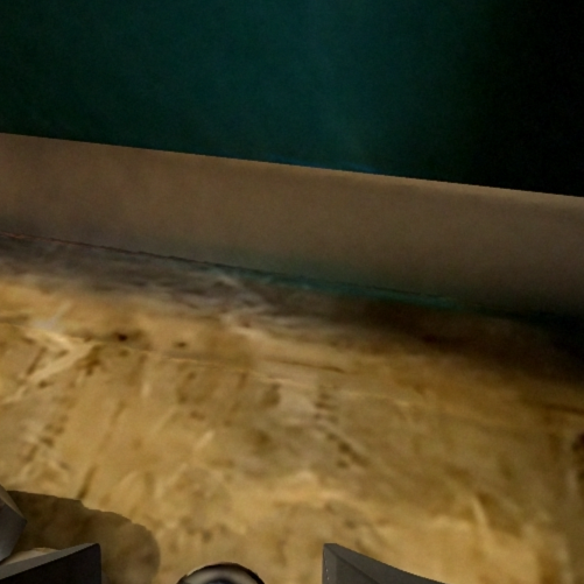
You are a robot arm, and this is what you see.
[INFO] the spot at pixel (x=154, y=148) vs the spot at pixel (x=380, y=1) farther: the spot at pixel (x=154, y=148)
[INFO] the spot at pixel (x=305, y=11) → the spot at pixel (x=366, y=79) length: 14 mm
[INFO] the spot at pixel (x=236, y=44) depth (from camera): 75 mm
[INFO] the spot at pixel (x=366, y=79) camera distance: 78 mm
